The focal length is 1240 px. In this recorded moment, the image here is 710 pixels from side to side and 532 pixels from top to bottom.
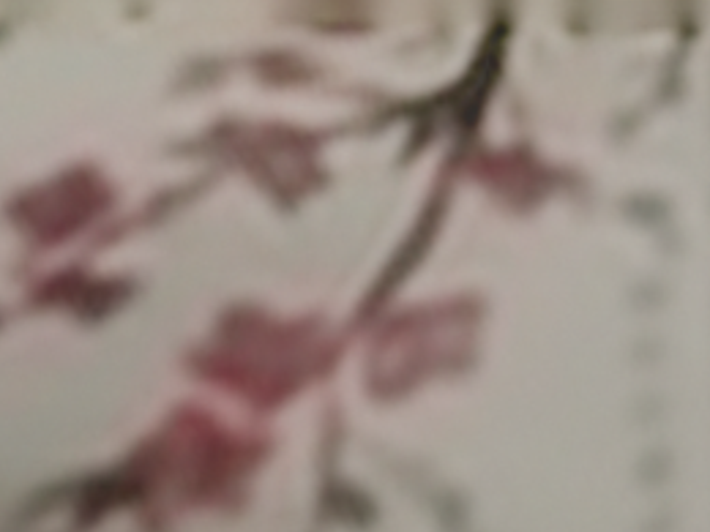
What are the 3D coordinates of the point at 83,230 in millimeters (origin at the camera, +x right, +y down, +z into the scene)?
(-26, -3, 117)

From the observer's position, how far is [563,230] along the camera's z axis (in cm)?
11.7

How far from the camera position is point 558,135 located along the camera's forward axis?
0.118 meters

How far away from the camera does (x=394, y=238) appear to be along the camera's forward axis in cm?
11.7

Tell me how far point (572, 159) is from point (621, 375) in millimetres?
21

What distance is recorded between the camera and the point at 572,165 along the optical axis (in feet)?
0.386

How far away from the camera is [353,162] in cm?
11.8

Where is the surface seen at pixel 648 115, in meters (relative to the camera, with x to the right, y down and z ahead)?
(0.028, -0.014, 0.118)

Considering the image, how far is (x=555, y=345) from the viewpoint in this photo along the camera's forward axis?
115 millimetres

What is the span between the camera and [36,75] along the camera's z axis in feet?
0.390

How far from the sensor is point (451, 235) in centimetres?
11.7

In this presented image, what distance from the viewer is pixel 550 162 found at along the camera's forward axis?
4.64 inches

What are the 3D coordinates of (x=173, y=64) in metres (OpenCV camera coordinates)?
(-0.018, -0.020, 0.119)
